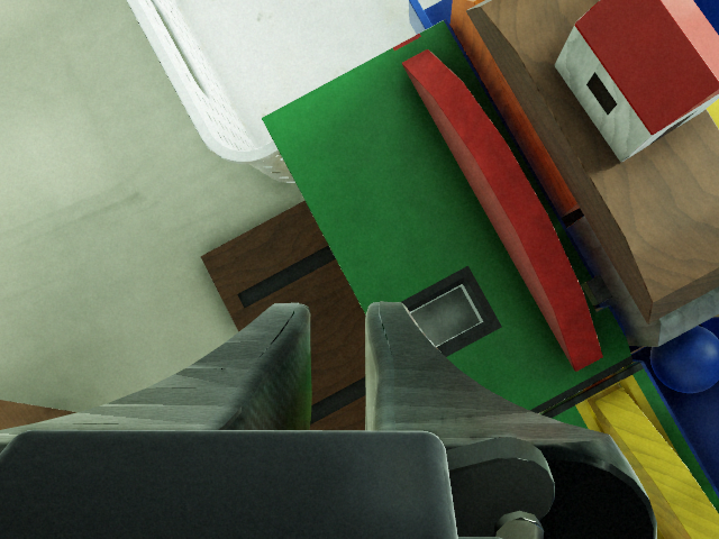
(1) Depth comparison between the hut at (627,49) and the brown block at (704,208): which is farther? Reply in plain English.
Solution: Comparing the hut at (627,49) with the brown block at (704,208), the object at greater depth is the brown block.
(2) Distance from the hut at (627,49) to the brown block at (704,208)? Reply in plain English.
Solution: Measured in 3D, the distance from the brown block at (704,208) to the hut at (627,49) is 1.9 in.
(3) Which lies at a shorter distance from the camera: the point at (403,49) or the point at (42,212)? Reply in plain English.
Solution: Out of the point at (403,49) and the point at (42,212), closest to the camera is the point at (403,49).
(4) how far away is the point at (48,181) from the camera in this shot
Reply in plain English.
Solution: From the lens, the point at (48,181) is about 14.6 in away.
(5) Checking: how far is the point at (39,195) from my camera right now? Reply in plain English.
Solution: Seen from the camera, the point at (39,195) lies at a depth of 14.6 in.
(6) Is the camera more than 4 in away from the point at (387,158)?
Solution: yes
(7) What distance is the point at (488,66) from the camera at? Reply in plain English.
Solution: From where the picture was taken, the point at (488,66) is about 8.5 in away.
(8) What's the camera's distance to the point at (711,130)? Reply in plain English.
Solution: Along the camera's viewing axis, the point at (711,130) is 6.6 in out.
